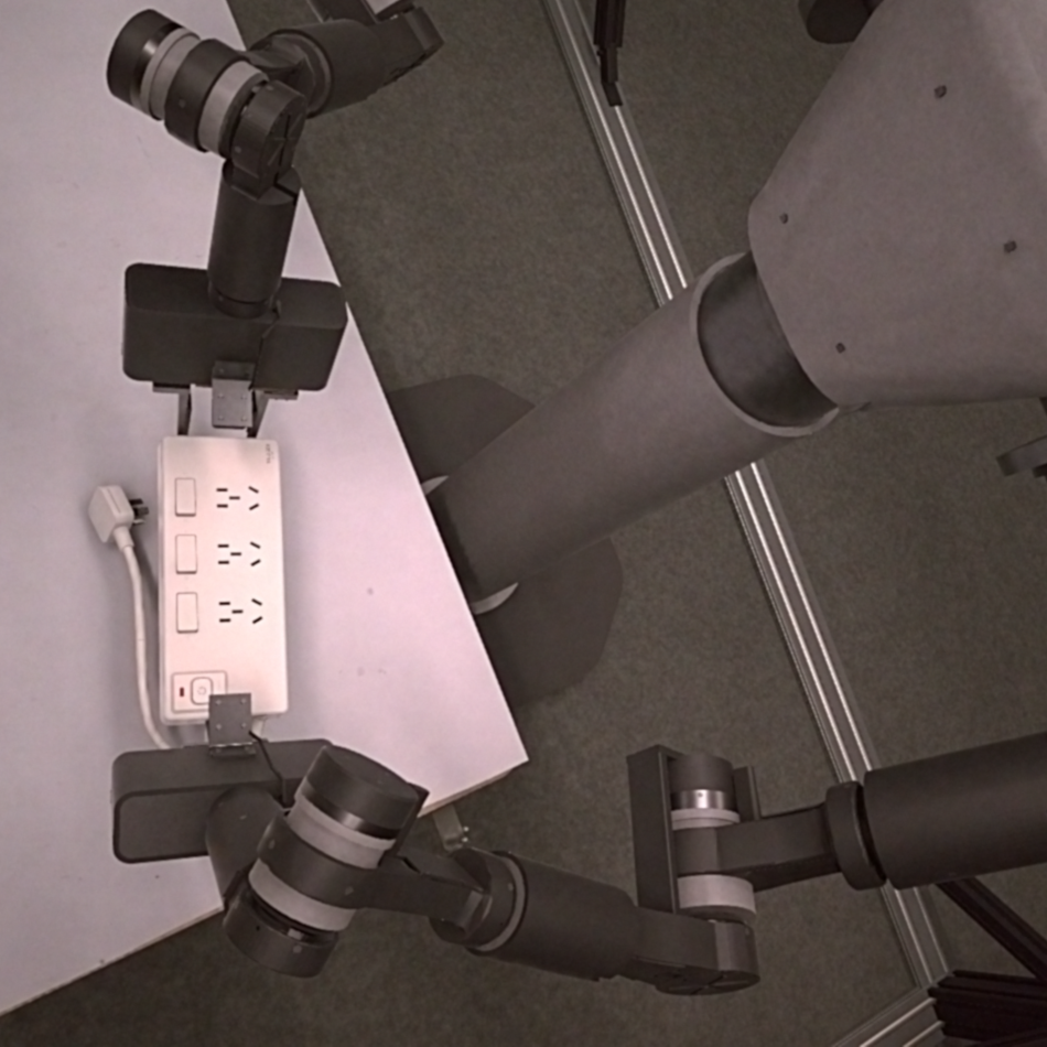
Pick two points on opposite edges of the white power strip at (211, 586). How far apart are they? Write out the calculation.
Physical size ≈ 9.0 cm
Edge pixels: (158, 587), (284, 586)
Apparent size = √((284 - 158)² + (587 - 586)²) = 126 px
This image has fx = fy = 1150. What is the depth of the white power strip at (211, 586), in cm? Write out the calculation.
Depth = focal length × physical size / apparent size = 1150 × 9.0 / 126 = 82.1 cm
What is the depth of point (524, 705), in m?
1.753
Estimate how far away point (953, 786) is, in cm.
74.8
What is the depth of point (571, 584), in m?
1.794
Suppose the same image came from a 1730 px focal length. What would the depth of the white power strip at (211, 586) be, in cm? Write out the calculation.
Depth = focal length × physical size / apparent size = 1730 × 9.0 / 126 = 123.6 cm
